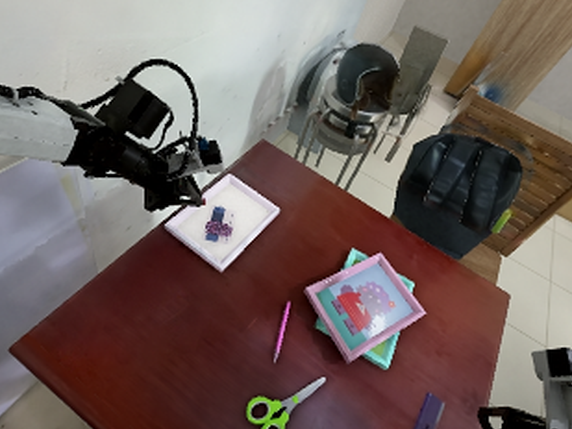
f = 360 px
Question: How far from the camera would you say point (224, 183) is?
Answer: approx. 29.4 inches

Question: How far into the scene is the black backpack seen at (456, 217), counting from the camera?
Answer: approx. 44.4 inches

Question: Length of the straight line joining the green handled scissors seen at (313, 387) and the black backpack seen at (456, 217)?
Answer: approx. 31.7 inches

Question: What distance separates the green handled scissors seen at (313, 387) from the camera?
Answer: approx. 21.8 inches

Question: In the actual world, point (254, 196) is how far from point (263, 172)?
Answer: approx. 3.3 inches

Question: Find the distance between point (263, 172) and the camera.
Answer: approx. 31.6 inches

